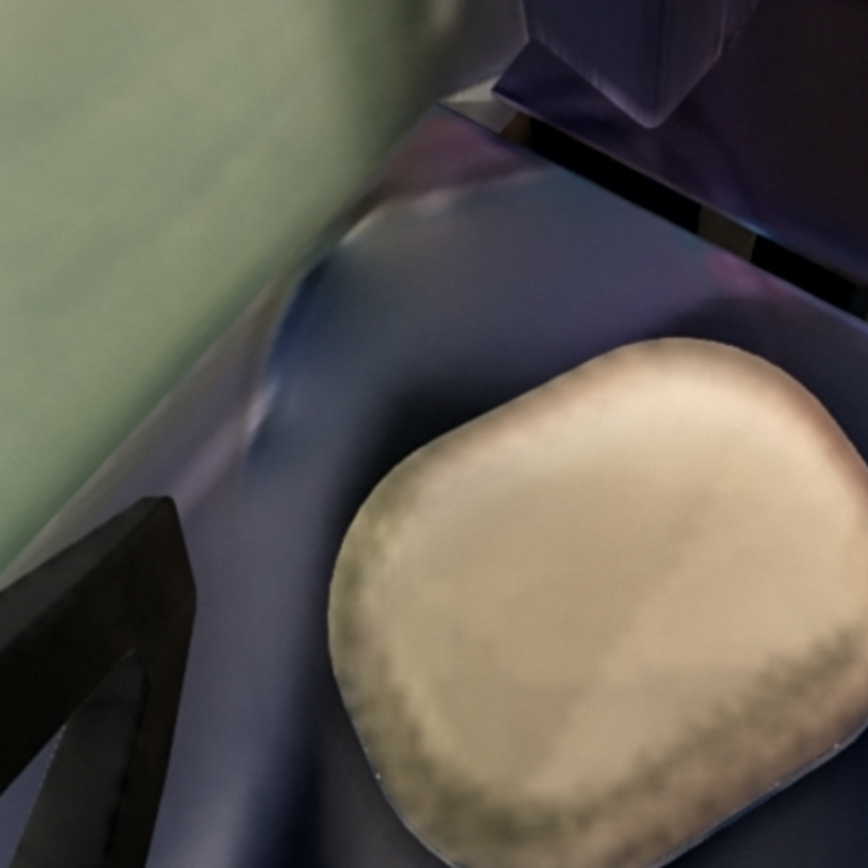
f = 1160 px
**Question:** How wide is the cream rounded block at (x=613, y=546), for grasping purposes?
**Answer:** 58 mm

**Question:** Depth to the cream rounded block at (x=613, y=546), please.
**Answer:** 116 mm

